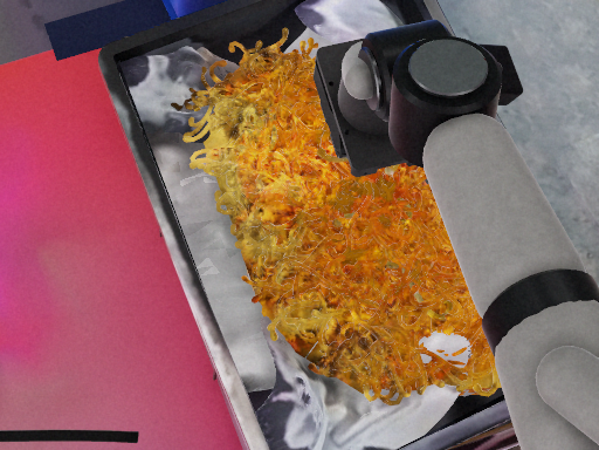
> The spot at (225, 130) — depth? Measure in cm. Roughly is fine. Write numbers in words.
One hundred one centimetres
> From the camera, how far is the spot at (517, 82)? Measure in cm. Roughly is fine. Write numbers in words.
Eighty-eight centimetres
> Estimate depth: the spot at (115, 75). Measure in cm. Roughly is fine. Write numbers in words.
Ninety-seven centimetres
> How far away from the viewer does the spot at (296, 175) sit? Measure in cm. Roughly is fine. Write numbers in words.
Ninety-nine centimetres
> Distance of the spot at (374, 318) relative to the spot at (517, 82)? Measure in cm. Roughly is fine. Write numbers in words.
Twenty-two centimetres
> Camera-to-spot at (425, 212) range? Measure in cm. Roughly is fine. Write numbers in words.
Ninety-eight centimetres
